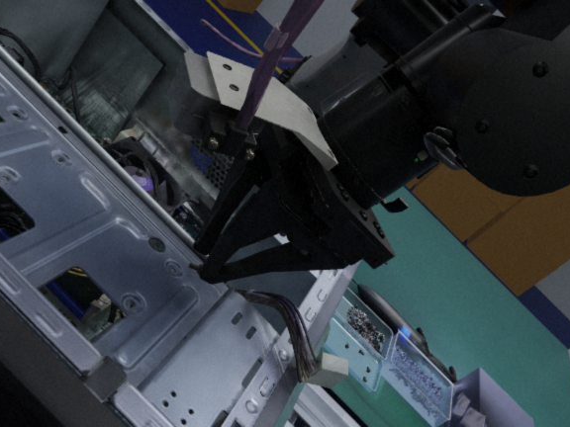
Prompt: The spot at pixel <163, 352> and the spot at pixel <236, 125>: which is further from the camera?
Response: The spot at pixel <163, 352>.

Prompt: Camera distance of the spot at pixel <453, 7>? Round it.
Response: Approximately 50 cm.

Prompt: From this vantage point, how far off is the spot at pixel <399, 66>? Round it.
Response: Approximately 29 cm.

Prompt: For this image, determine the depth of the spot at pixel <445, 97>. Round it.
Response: Approximately 23 cm.

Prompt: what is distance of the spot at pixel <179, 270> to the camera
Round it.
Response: Approximately 35 cm.

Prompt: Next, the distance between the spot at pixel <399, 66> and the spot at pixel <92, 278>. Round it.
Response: Approximately 19 cm.

